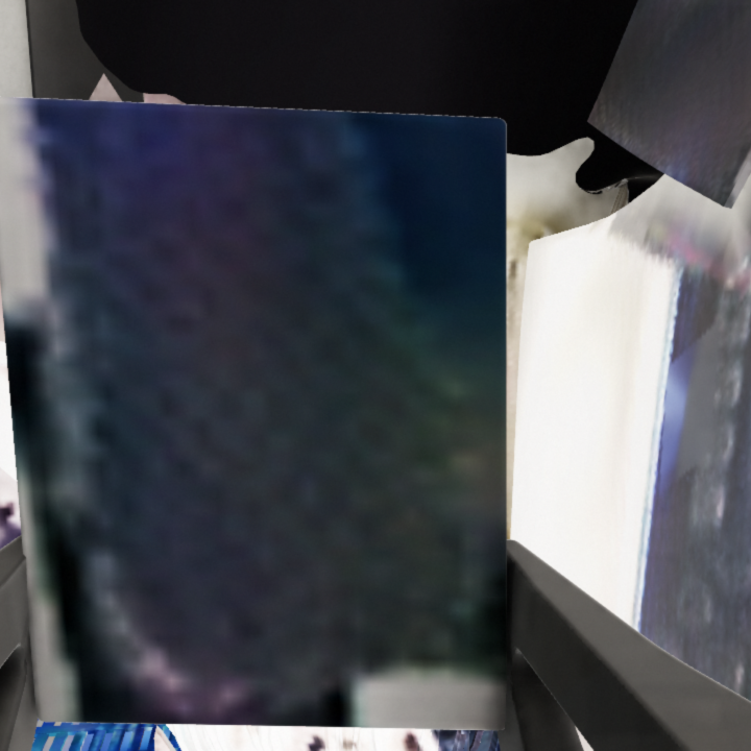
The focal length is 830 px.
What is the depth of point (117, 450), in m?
0.098
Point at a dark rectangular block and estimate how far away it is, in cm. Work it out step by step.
Position in the image: (281, 417)
Opposite edges: (246, 107), (246, 725)
Apparent span = 725 - 107 = 618 px
Physical span ≈ 7.4 cm
Distance from the camera = focal length · physical span / apparent span = 830 · 7.4 / 618 = 9.9 cm
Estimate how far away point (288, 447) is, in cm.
9.9
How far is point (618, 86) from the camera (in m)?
0.212
